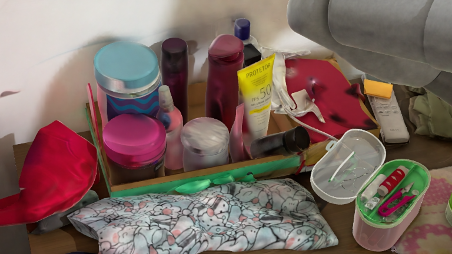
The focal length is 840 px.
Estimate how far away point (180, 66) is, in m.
1.33
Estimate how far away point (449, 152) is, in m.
1.40
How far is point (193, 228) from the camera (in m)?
1.22
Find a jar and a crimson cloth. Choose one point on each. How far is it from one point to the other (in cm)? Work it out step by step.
Jar: pixel (138, 150), depth ≈ 124.0 cm
Crimson cloth: pixel (46, 163), depth ≈ 124.2 cm
Gap in the image plane ≈ 13.6 cm
Depth gap = 124.2 − 124.0 = 0.2 cm
Straight-line distance = √(gap in the image plane² + depth gap²) = √(13.6² + 0.2²) = 13.6 cm
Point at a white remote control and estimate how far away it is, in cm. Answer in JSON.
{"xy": [390, 129], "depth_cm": 141.9}
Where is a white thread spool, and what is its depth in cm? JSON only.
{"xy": [372, 186], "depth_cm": 123.9}
